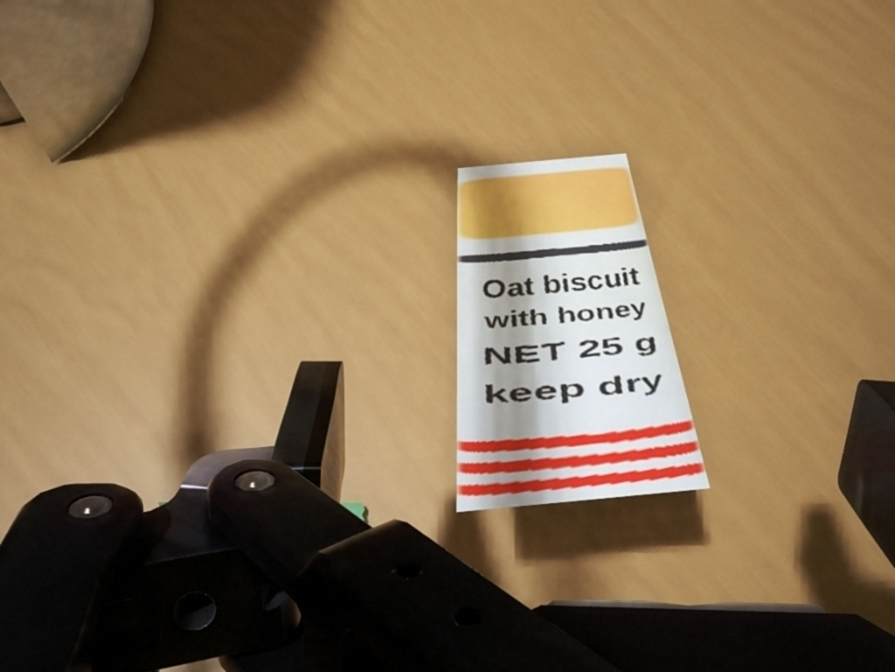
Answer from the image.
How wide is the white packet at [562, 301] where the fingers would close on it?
4.9 cm or so.
